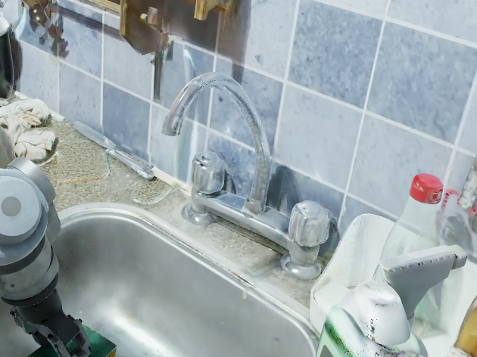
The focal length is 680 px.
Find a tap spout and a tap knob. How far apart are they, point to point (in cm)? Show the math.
Tap spout: pixel (180, 105), depth ≈ 68.6 cm
Tap knob: pixel (303, 227), depth ≈ 83.5 cm
Difference in the image plane ≈ 20.7 cm
Depth difference = 83.5 − 68.6 = 14.9 cm
Total distance = √(difference in the image plane² + depth difference²) = √(20.7² + 14.9²) = 25.5 cm
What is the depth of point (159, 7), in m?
0.938
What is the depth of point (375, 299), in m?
0.450
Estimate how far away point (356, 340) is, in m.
0.447
